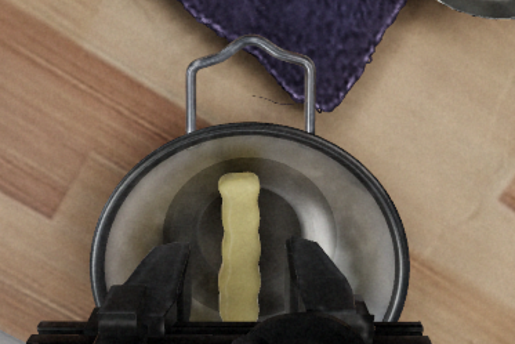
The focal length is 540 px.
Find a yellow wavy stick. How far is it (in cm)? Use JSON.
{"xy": [236, 249], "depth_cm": 18.0}
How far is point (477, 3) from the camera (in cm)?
15.8
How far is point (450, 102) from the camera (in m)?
0.184
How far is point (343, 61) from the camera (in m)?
0.170
